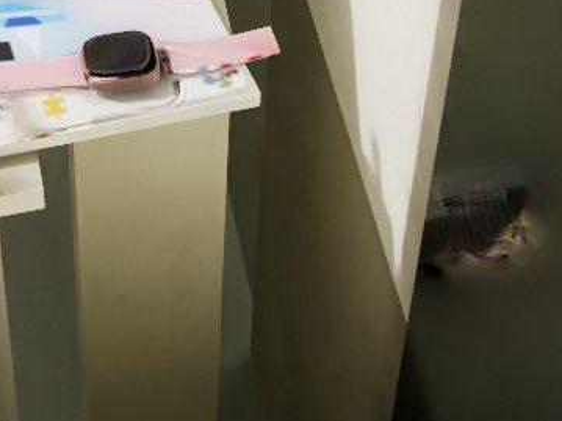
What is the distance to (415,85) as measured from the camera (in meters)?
1.194

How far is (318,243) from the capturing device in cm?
154.2

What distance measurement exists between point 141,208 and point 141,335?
147mm

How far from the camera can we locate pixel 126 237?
4.703 feet

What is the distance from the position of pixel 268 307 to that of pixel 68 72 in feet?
1.892

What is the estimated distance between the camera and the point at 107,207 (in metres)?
1.403

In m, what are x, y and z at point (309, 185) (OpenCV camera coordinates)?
(0.019, -0.017, 1.541)

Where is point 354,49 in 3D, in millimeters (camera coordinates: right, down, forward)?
(42, -93, 1328)

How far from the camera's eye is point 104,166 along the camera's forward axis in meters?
1.368

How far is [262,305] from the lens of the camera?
183.2 centimetres

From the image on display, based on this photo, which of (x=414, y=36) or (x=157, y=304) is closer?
(x=414, y=36)

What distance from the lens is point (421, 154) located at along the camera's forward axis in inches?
47.45

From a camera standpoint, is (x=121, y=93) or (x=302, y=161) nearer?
(x=121, y=93)

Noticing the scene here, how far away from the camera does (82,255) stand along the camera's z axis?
144.2 centimetres

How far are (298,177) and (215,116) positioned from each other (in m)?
0.236

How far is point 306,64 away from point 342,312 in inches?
6.38

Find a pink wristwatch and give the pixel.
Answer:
(133, 68)

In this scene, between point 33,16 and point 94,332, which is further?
point 94,332
